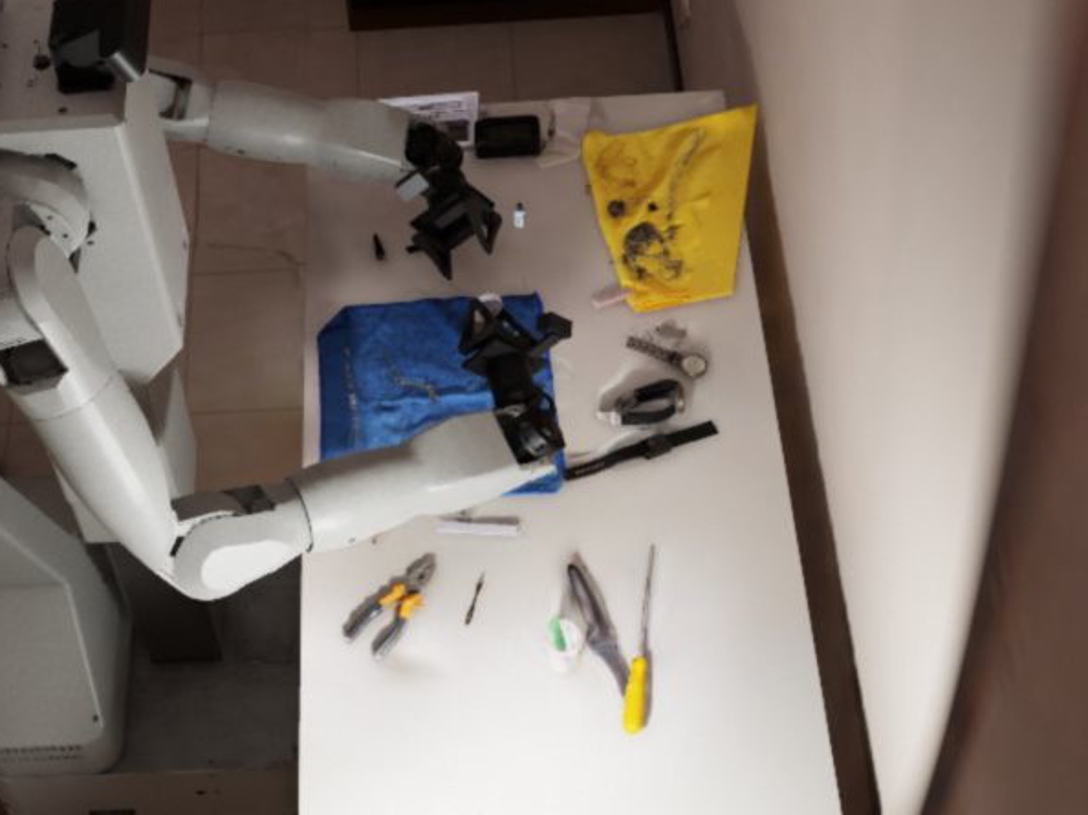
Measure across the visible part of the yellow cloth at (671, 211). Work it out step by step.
Actual size ≈ 21.4 cm
Edge pixels: (601, 223), (745, 200)
Size in pixels = √((745 − 601)² + (223 − 200)²) = 146 px
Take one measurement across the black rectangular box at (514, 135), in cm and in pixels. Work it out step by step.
Actual size ≈ 9.8 cm
Edge pixels: (474, 139), (540, 134)
Size in pixels = √((540 − 474)² + (139 − 134)²) = 66 px
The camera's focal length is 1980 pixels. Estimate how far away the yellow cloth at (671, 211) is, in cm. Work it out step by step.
Depth = focal length × actual size / size in pixels = 1980 × 21.4 / 146 = 290.2 cm
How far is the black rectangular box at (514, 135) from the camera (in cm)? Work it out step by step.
Depth = focal length × actual size / size in pixels = 1980 × 9.8 / 66 = 294.0 cm
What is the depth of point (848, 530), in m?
2.468
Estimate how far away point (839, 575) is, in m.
2.552
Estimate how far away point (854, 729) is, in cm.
250.7
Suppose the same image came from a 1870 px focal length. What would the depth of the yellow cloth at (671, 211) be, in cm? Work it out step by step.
Depth = focal length × actual size / size in pixels = 1870 × 21.4 / 146 = 274.1 cm
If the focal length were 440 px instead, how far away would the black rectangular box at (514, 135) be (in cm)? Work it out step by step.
Depth = focal length × actual size / size in pixels = 440 × 9.8 / 66 = 65.3 cm
